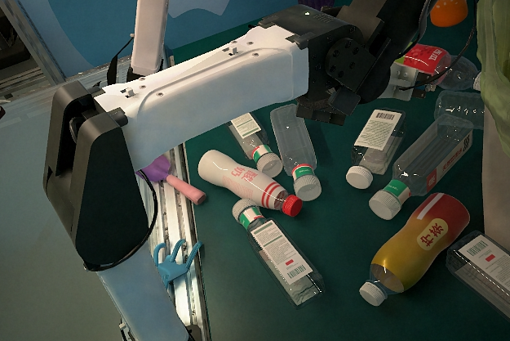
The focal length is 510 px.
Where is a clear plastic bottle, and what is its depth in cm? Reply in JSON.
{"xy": [423, 158], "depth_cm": 75.8}
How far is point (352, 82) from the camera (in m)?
0.470
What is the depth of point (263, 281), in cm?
77.4
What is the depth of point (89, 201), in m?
0.383
